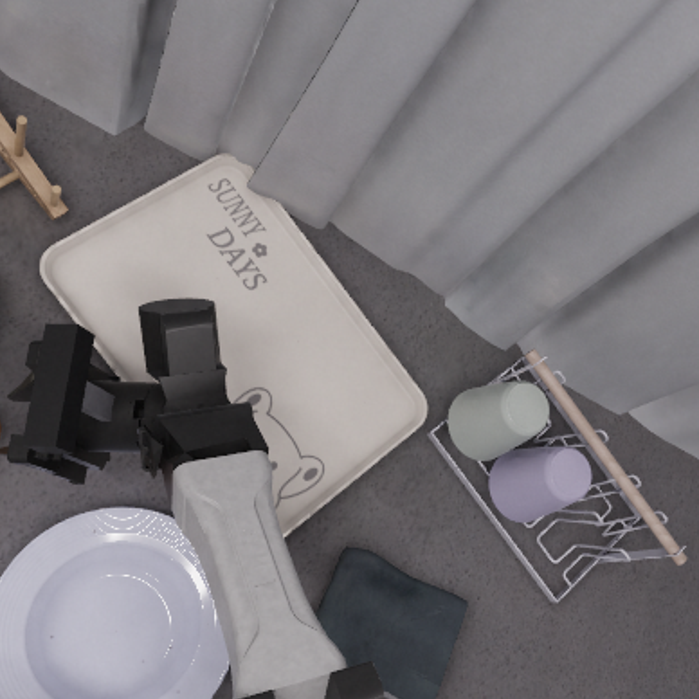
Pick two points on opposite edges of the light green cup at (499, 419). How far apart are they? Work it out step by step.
Real span ≈ 7.8 cm
Endpoints: (482, 385), (514, 448)
Span in pixels = √((514 - 482)² + (448 - 385)²) = 71 px
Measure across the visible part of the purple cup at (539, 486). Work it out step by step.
Real span ≈ 8.2 cm
Endpoints: (539, 446), (539, 518)
Span in pixels = 518 - 446 = 72 px
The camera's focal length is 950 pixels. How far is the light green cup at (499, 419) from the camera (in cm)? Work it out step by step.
Depth = focal length × real span / span in pixels = 950 × 7.8 / 71 = 104.4 cm
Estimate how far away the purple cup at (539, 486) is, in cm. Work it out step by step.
Depth = focal length × real span / span in pixels = 950 × 8.2 / 72 = 108.2 cm
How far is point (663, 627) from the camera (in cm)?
117.5
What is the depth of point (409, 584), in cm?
104.3
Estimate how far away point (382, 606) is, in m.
1.024
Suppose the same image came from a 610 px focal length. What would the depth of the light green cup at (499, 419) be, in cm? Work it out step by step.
Depth = focal length × real span / span in pixels = 610 × 7.8 / 71 = 67.0 cm
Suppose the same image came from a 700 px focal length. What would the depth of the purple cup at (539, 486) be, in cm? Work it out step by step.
Depth = focal length × real span / span in pixels = 700 × 8.2 / 72 = 79.7 cm
